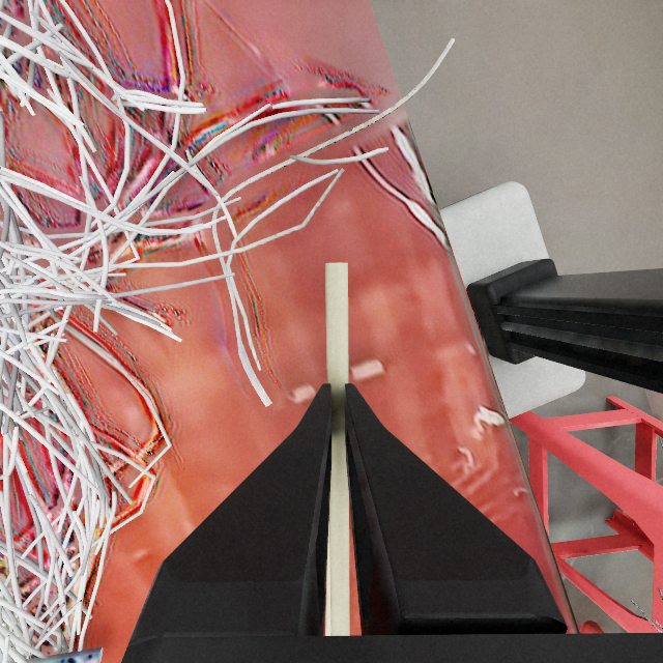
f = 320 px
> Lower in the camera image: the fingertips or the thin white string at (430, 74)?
The fingertips.
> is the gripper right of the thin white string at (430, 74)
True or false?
false
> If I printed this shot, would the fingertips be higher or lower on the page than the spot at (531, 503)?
Higher.
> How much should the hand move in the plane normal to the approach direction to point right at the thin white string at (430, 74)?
Right by 1.8 in, then up by 4.2 in.
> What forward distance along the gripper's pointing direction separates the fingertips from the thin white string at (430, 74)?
Approx. 4.4 in.
